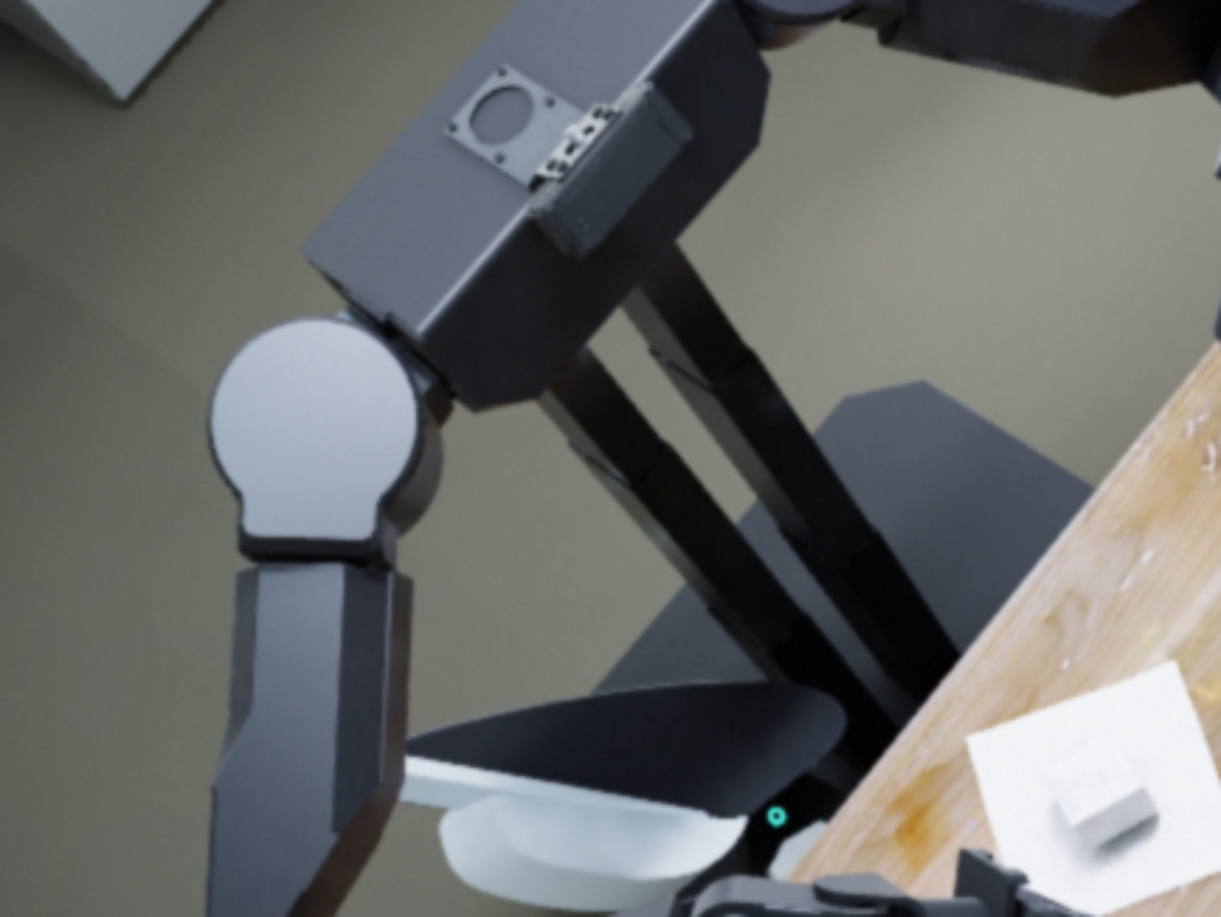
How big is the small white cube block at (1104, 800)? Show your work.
Real span ~ 6.7 cm
Edge pixels: (1073, 745), (1123, 832)
Span in the image = sqrt((1123 - 1073)**2 + (832 - 745)**2) = 100 px
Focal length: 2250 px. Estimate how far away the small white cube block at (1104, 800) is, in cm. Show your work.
Depth = focal length * real span / span in the image = 2250 * 6.7 / 100 = 150.8 cm
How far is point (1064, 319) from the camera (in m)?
2.65
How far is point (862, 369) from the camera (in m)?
2.72
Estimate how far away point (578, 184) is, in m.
1.17
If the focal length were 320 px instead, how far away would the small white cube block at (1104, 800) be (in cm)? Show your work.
Depth = focal length * real span / span in the image = 320 * 6.7 / 100 = 21.4 cm
